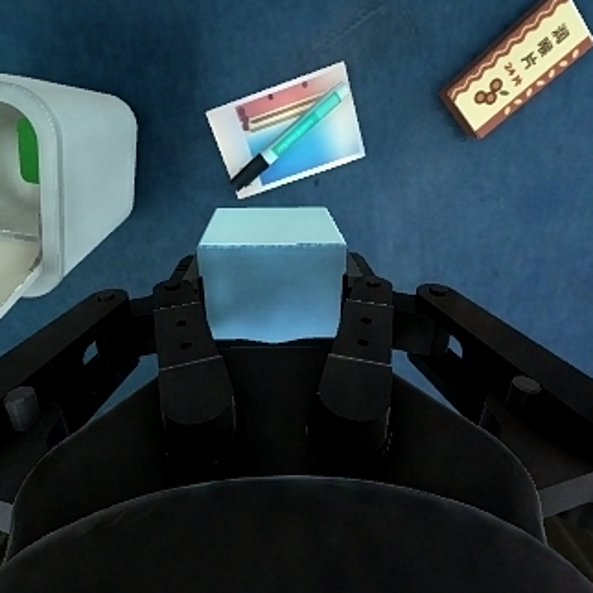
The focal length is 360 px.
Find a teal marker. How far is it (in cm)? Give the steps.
Location: (273, 151)
Opposite edges: (265, 158), (346, 86)
Span in the image = √((346 - 265)² + (158 - 86)²) = 108 px
Actual span ≈ 10.1 cm
Depth = focal length · actual span / span in the image = 360 · 10.1 / 108 = 33.7 cm
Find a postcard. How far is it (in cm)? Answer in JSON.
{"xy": [242, 129], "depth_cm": 37.0}
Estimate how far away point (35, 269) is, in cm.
24.1
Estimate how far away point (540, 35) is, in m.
0.32
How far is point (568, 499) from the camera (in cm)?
6.5
